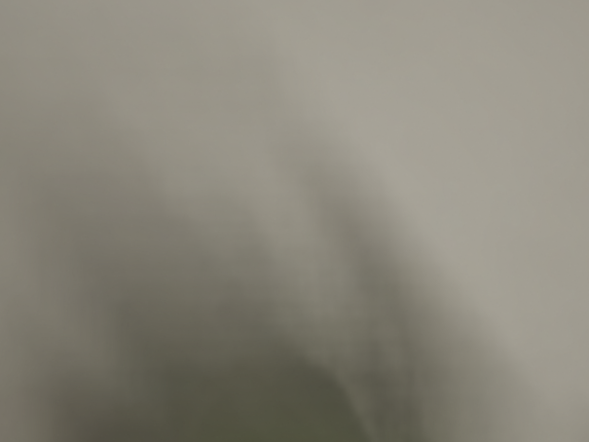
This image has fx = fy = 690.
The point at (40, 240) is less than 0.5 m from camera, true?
Yep
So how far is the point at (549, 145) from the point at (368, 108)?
About 0.055 m
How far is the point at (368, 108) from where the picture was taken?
About 0.207 m
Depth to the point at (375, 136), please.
About 0.205 m
